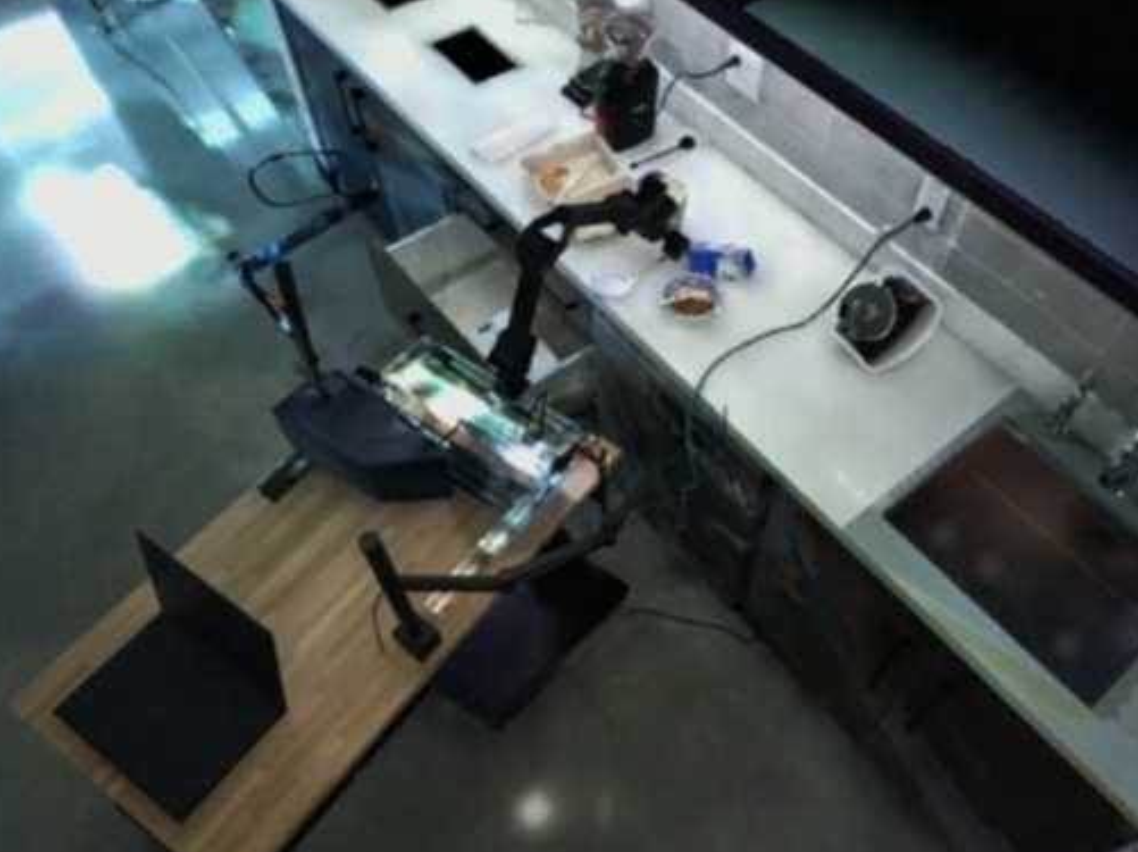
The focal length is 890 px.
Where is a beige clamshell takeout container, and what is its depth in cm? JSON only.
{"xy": [605, 178], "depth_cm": 234.6}
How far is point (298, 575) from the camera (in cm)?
182.2
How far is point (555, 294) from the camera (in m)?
2.350
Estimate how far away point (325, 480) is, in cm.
194.9
